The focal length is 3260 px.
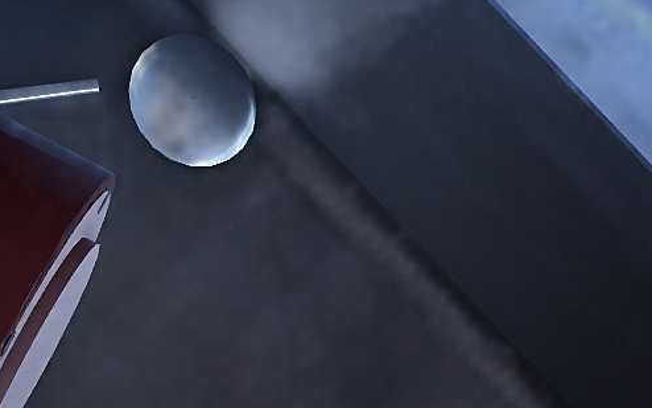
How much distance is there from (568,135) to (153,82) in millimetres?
176

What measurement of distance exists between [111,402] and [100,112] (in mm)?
61

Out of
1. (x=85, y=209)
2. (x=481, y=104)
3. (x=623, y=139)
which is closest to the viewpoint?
(x=85, y=209)

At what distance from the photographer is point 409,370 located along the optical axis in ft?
2.23

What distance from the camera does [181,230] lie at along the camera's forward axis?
681mm

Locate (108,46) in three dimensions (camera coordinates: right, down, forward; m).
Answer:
(-0.046, -0.033, 0.686)

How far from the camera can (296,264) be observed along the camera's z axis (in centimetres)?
68.1

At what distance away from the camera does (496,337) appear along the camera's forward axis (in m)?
0.68

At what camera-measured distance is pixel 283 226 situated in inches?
26.86

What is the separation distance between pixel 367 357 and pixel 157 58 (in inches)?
3.00

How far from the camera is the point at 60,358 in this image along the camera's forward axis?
2.211 feet

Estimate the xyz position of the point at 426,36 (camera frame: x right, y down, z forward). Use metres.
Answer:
(0.017, -0.028, 0.547)

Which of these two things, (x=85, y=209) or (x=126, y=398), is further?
(x=126, y=398)

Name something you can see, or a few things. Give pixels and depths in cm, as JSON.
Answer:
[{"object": "steel spoon", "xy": [192, 94], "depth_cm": 67.9}]

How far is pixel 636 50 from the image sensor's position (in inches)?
19.65

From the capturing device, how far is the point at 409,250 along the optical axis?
0.68 m

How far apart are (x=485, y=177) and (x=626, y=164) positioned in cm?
8.3

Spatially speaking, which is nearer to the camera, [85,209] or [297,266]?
[85,209]
